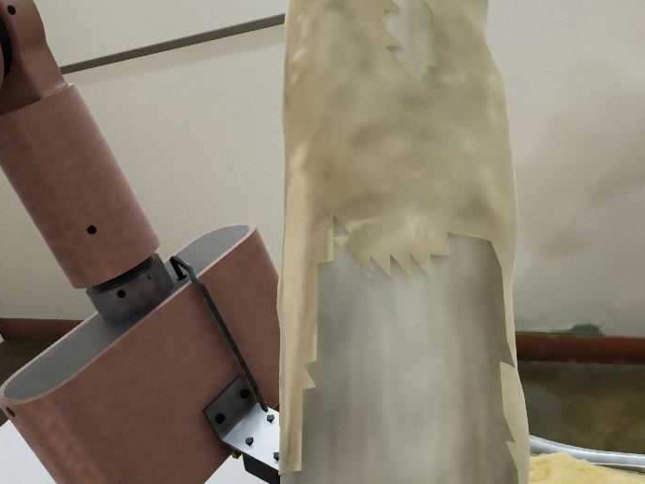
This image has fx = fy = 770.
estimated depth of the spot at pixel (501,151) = 15.3cm
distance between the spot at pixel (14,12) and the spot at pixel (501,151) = 22.3cm
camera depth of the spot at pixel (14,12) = 30.0cm
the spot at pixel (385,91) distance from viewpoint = 15.2cm
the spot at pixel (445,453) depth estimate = 12.5cm
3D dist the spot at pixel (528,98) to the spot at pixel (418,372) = 154.2cm
